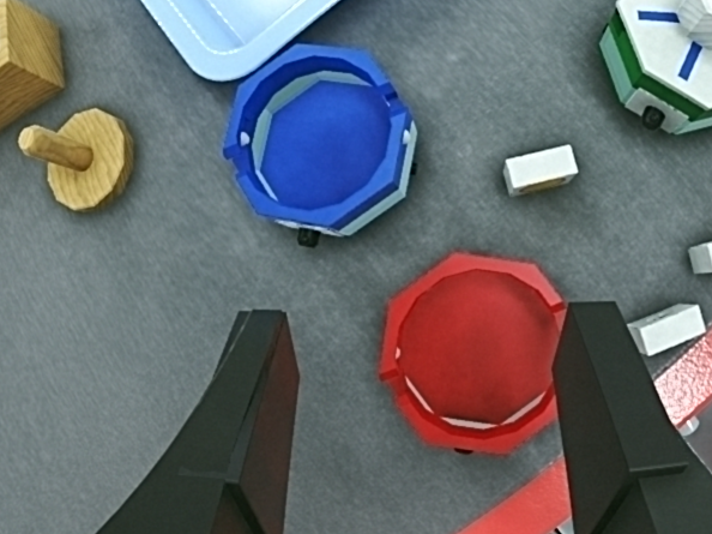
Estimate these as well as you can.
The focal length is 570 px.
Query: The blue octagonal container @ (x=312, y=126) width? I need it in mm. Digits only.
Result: 76
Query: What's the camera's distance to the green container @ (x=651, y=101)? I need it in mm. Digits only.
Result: 236
